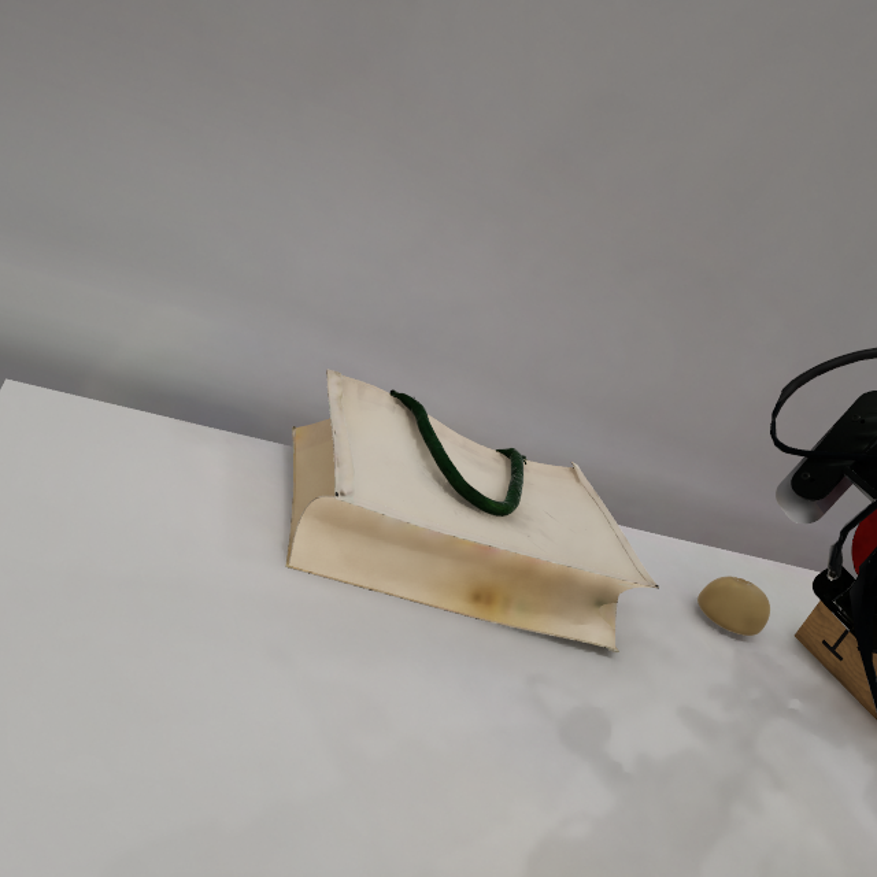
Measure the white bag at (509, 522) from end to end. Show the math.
Physical size ≈ 34.4 cm
Opposite edges: (293, 464), (638, 558)
Apparent size = √((638 - 293)² + (558 - 464)²) = 358 px
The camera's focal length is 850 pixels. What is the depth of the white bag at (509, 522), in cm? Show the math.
Distance = focal length × physical size / apparent size = 850 × 34.4 / 358 = 81.7 cm
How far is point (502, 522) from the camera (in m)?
0.782
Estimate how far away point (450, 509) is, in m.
0.752
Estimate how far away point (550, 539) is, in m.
0.786
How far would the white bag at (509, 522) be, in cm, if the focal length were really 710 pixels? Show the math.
Distance = focal length × physical size / apparent size = 710 × 34.4 / 358 = 68.2 cm
